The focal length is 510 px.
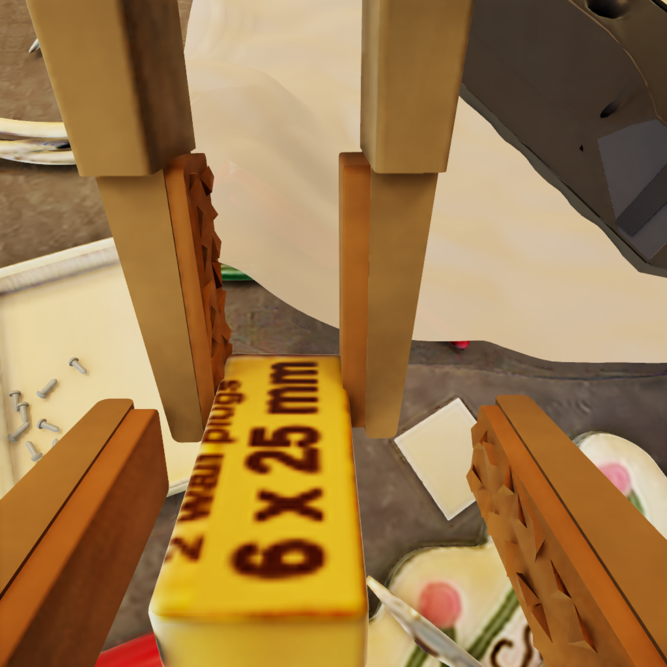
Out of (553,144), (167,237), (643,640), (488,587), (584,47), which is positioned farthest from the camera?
(553,144)

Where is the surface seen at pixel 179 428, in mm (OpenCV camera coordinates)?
(-21, 13, 68)

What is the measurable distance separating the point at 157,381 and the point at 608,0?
0.25 m

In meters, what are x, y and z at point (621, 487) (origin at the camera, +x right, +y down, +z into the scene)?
(0.106, 0.057, 0.187)

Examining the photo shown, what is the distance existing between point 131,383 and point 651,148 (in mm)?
223

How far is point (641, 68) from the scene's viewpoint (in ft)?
0.63

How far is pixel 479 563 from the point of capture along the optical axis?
7.08 inches

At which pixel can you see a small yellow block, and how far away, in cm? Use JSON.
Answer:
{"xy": [266, 429], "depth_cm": 5.8}

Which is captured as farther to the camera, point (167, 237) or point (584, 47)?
point (584, 47)

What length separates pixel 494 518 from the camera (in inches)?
2.17

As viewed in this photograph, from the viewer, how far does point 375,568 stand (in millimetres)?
187

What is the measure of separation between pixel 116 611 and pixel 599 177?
0.23 m

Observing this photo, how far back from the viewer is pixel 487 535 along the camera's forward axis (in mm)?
190

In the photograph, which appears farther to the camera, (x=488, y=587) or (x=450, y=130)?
(x=488, y=587)

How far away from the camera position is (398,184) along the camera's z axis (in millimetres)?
54

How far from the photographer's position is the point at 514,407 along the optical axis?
0.197 feet

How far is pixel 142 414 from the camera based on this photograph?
5.9 cm

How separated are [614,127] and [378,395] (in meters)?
0.19
